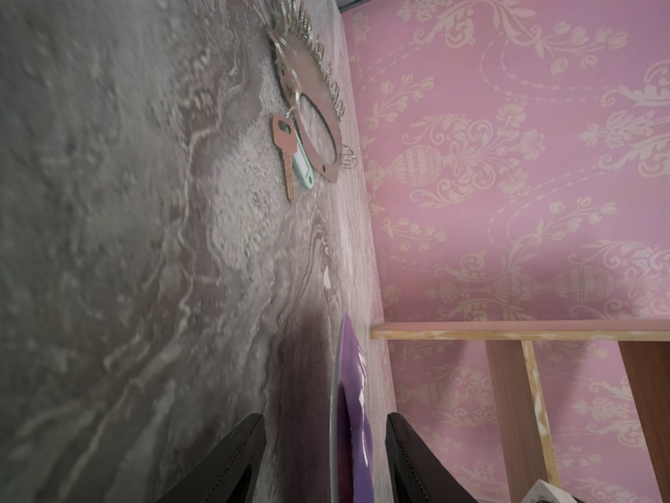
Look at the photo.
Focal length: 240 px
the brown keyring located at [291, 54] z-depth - 0.180m
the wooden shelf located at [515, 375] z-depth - 0.350m
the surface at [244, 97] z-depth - 0.126m
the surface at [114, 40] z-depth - 0.069m
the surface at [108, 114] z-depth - 0.066m
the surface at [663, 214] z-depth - 0.408m
